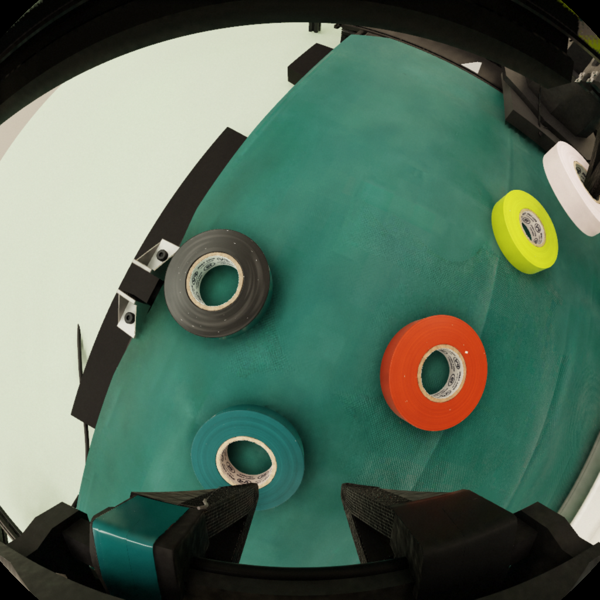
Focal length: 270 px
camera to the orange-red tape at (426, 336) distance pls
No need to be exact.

That's 16 cm.

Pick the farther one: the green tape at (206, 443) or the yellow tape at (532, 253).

The yellow tape.

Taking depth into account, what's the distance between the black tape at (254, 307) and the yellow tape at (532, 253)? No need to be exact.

I get 23 cm.

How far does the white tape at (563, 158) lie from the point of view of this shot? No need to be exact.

Roughly 11 cm.

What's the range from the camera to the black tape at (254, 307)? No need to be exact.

About 16 cm from the camera.

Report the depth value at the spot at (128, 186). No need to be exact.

That's 30 cm.

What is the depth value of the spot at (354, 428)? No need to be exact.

Looks like 16 cm.

